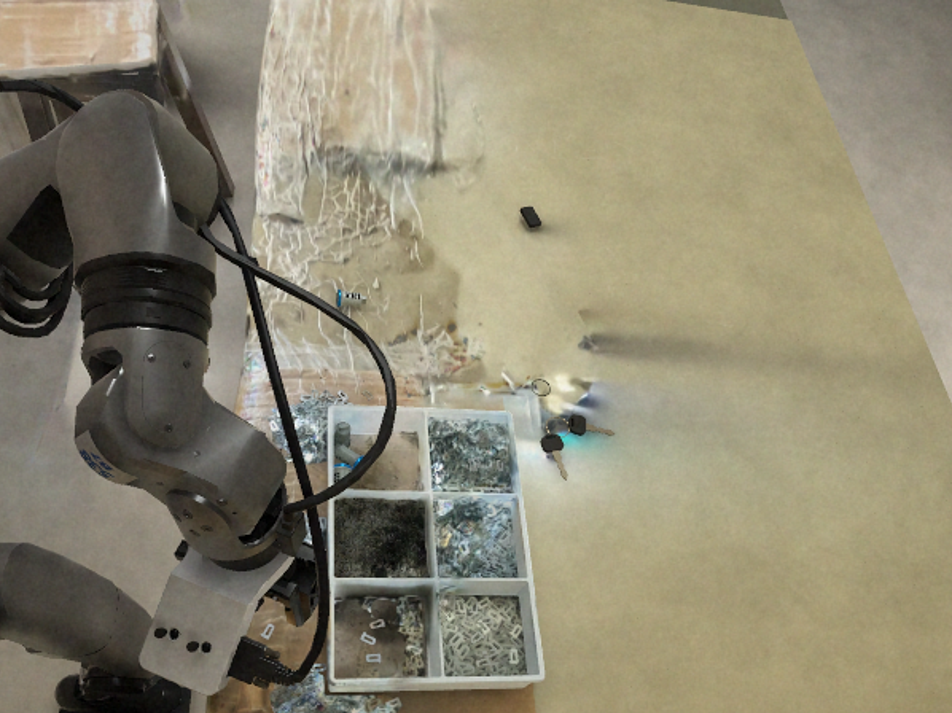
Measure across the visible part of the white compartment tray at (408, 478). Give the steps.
Real span ≈ 16.2 cm
Edges: (328, 550), (528, 545)
Apparent span = √((528 - 328)² + (550 - 545)²) = 200 px
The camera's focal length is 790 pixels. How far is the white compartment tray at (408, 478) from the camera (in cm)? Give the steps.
Depth = focal length · real span / apparent span = 790 · 16.2 / 200 = 64.0 cm
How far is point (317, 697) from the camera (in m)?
0.59
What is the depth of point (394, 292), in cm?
79.7
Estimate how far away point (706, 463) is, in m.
0.77
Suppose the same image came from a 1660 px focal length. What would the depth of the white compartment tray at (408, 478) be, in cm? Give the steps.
Depth = focal length · real span / apparent span = 1660 · 16.2 / 200 = 134.5 cm
